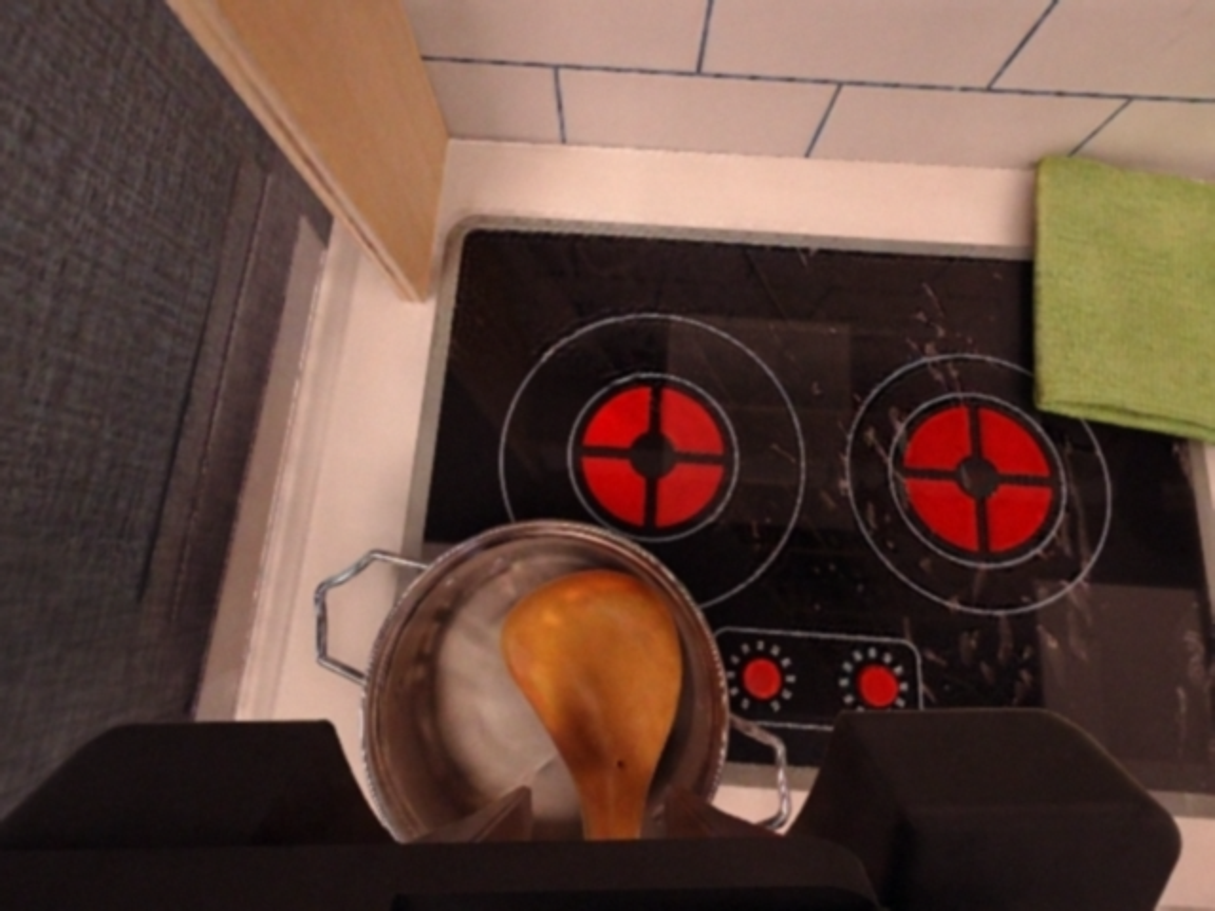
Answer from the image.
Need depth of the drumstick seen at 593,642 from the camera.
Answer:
15.1 cm
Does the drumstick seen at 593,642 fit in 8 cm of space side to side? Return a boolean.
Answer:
true
